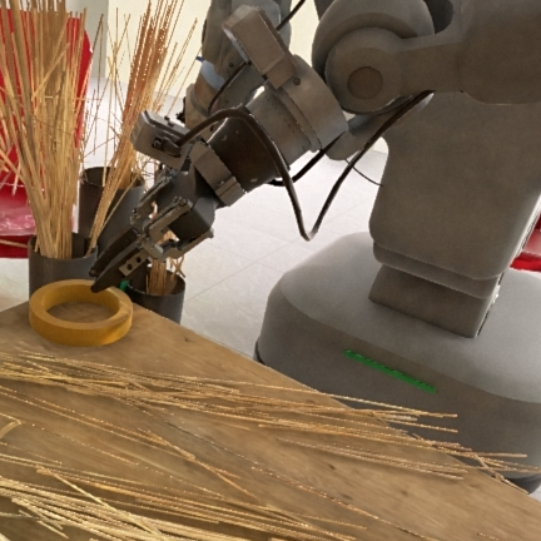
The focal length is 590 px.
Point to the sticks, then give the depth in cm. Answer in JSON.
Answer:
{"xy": [65, 188], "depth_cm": 86.6}

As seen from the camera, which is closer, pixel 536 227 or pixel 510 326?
pixel 510 326

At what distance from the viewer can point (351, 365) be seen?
103.4cm

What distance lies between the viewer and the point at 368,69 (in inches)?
18.31

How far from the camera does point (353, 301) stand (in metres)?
1.102

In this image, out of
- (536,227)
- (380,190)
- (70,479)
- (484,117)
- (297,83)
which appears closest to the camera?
(70,479)

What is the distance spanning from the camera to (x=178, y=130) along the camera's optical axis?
47.2 cm

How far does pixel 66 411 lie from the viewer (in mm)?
450

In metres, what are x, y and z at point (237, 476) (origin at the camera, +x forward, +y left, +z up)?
(0.424, 0.024, -0.153)

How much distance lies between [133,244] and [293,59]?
193mm

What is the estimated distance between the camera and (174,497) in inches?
15.29

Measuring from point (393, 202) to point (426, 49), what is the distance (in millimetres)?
442

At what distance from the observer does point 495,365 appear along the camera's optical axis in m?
0.993

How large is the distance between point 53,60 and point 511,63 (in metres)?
0.559

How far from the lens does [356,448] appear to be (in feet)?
1.603

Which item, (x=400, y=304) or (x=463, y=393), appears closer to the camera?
(x=463, y=393)

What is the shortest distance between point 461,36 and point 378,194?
0.463 m

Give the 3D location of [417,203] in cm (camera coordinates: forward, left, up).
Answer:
(87.4, -20.3, 9.1)
